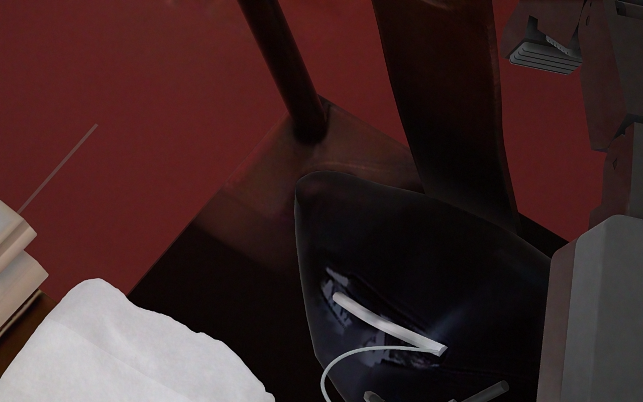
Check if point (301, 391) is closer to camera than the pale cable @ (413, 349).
no
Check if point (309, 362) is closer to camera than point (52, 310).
no
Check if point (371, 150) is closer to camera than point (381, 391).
no
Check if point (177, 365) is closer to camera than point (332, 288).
yes
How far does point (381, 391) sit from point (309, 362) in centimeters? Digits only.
17.4
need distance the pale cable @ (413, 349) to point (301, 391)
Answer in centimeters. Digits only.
19.7
